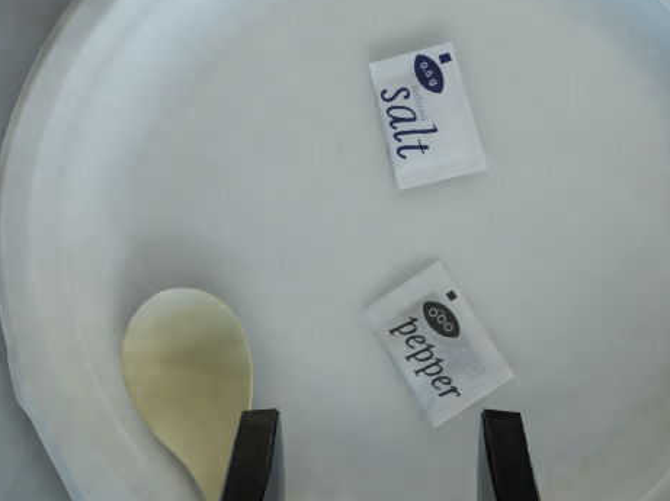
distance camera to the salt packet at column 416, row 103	0.29 m
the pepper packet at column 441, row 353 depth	0.29 m
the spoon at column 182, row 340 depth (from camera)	0.30 m
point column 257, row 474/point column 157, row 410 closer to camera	point column 257, row 474
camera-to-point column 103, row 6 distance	0.29 m
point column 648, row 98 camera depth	0.28 m
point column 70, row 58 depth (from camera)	0.29 m
